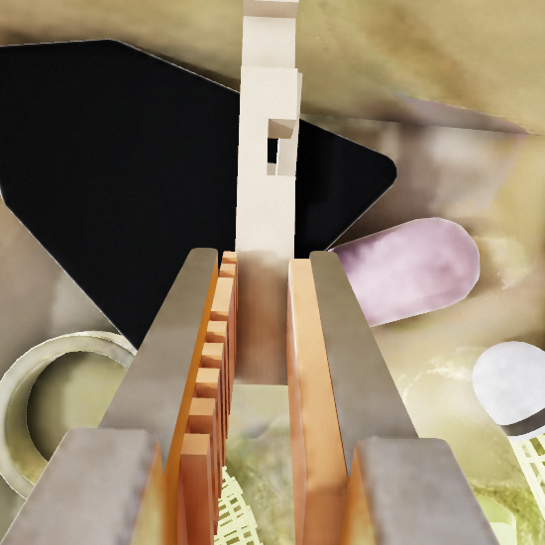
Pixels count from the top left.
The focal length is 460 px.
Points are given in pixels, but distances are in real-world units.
distance between point [364, 489] and point [537, 408] ... 127mm.
point [245, 135] z-depth ... 73mm.
closest to lens, the yellow shuttlecock at [234, 524] or point [181, 114] ... Point [181, 114].
camera-to-point [539, 490] distance ... 138mm.
the yellow shuttlecock at [234, 524] / point [245, 135] distance ... 126mm.
point [403, 326] observed depth ... 158mm.
point [364, 489] depth from viewpoint ... 30mm.
